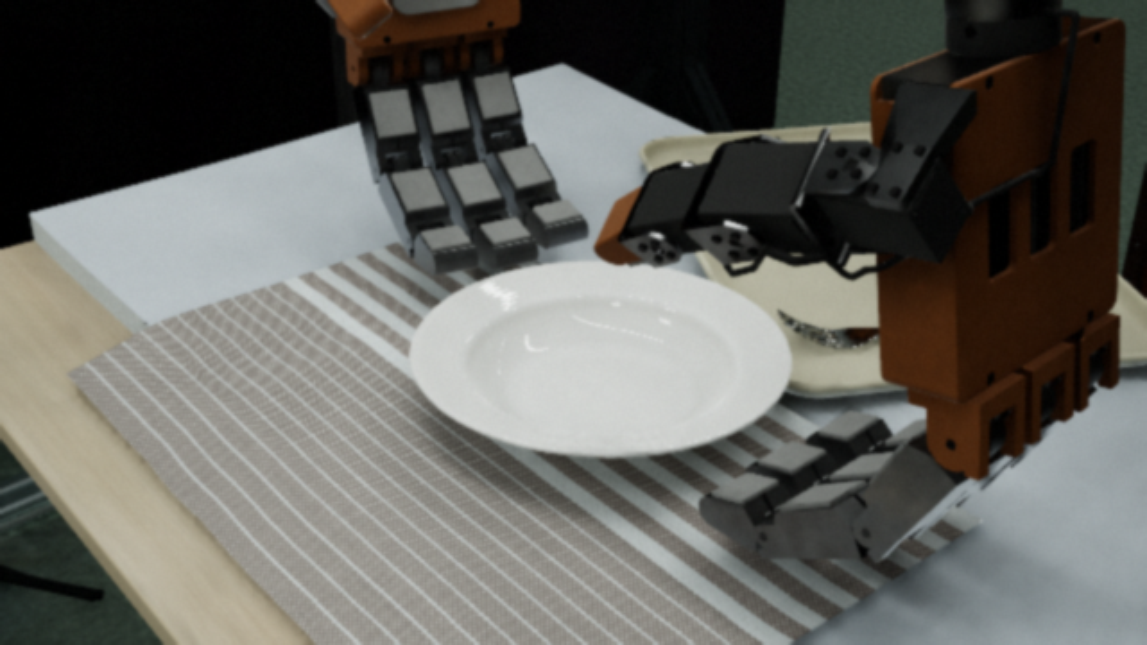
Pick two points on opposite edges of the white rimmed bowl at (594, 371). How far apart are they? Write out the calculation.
Real span: about 21.1 cm
Edge pixels: (410, 349), (791, 370)
Span in the image = sqrt((791 - 410)^2 + (370 - 349)^2) = 382 px
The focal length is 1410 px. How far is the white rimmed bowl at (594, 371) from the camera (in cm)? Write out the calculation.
Depth = focal length * real span / span in the image = 1410 * 21.1 / 382 = 77.9 cm
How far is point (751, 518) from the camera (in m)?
0.65
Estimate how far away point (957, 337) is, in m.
0.52
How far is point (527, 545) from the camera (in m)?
0.69
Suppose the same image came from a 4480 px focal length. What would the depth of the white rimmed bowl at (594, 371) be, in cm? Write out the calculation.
Depth = focal length * real span / span in the image = 4480 * 21.1 / 382 = 247.5 cm
